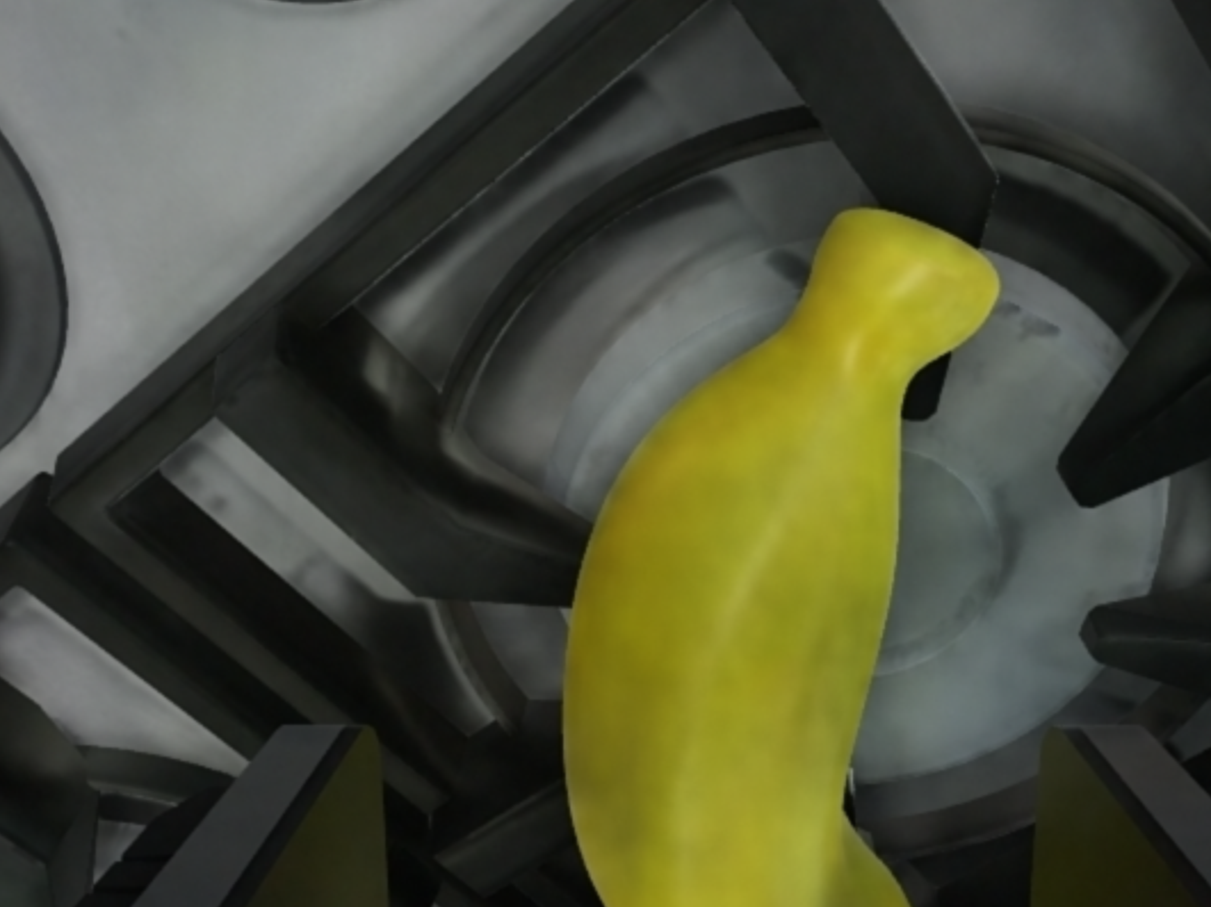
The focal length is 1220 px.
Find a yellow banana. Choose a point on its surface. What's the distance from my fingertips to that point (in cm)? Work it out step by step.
Where the fingertips would meet: pixel (711, 851), depth ≈ 9.8 cm
Yellow banana: pixel (751, 716), depth ≈ 10.4 cm
Ahead = object depth - fingertip depth = 10.4 - 9.8 = 0.6 cm
Right of the fingertips ≈ 0.4 cm
Down from the fingertips ≈ -1.0 cm
Total distance = √(ahead² + right² + down²) = √(0.6² + 0.4² + (-1.0)²) = 1.2 cm
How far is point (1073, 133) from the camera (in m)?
0.129
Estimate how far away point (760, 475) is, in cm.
10.2
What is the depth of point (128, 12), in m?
0.123
